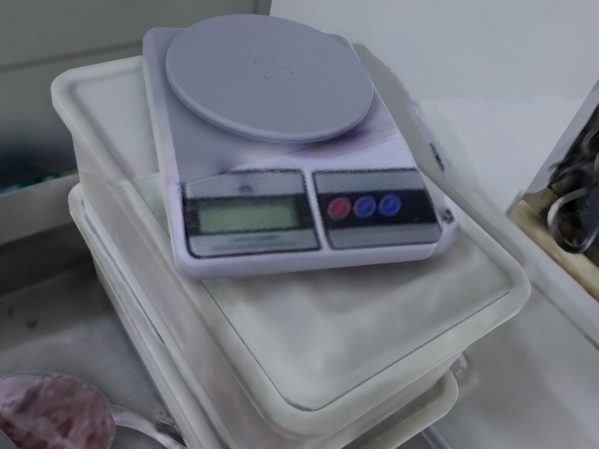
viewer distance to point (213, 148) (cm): 35
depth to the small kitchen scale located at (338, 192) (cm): 35
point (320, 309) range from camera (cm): 33
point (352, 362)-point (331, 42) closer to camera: point (352, 362)
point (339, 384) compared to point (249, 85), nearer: point (339, 384)
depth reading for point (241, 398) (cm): 33
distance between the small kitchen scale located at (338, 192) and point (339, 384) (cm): 11
